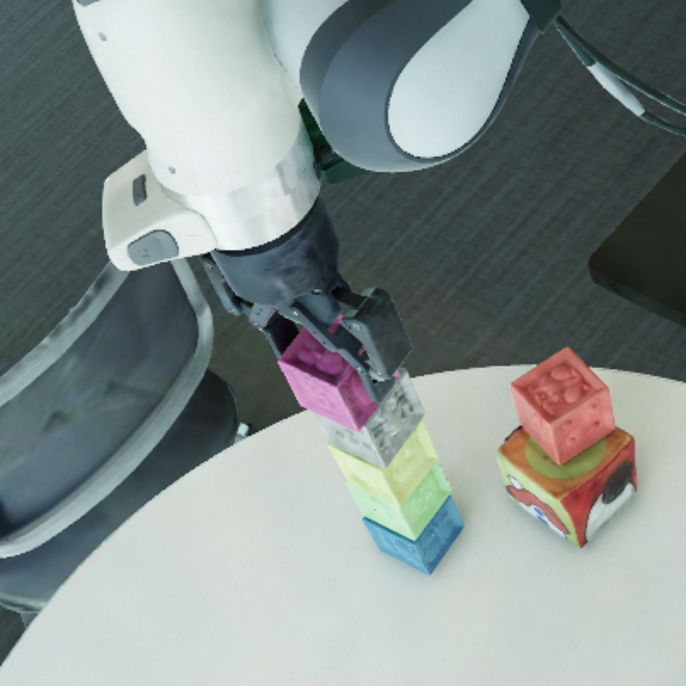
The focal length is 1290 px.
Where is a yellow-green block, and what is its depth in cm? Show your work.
Pixel: (417, 451)
Edge pixels: (347, 479), (439, 456)
Size in pixels = sqrt((439 - 347)**2 + (479 - 456)**2) = 95 px
True size ~ 7.4 cm
Distance from the camera = focal length * true size / size in pixels = 1290 * 7.4 / 95 = 100.5 cm
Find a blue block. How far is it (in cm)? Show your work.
Pixel: (443, 523)
Edge pixels: (379, 549), (460, 530)
Size in pixels = sqrt((460 - 379)**2 + (549 - 530)**2) = 83 px
True size ~ 7.1 cm
Distance from the camera = focal length * true size / size in pixels = 1290 * 7.1 / 83 = 110.3 cm
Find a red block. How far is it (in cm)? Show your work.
Pixel: (569, 426)
Edge pixels: (537, 366), (591, 445)
Size in pixels = sqrt((591 - 537)**2 + (445 - 366)**2) = 96 px
True size ~ 7.5 cm
Distance from the camera = focal length * true size / size in pixels = 1290 * 7.5 / 96 = 100.8 cm
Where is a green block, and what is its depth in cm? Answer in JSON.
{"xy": [421, 516], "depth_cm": 103.2}
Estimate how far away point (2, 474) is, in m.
1.52
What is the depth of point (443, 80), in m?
0.59
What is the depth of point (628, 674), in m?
0.98
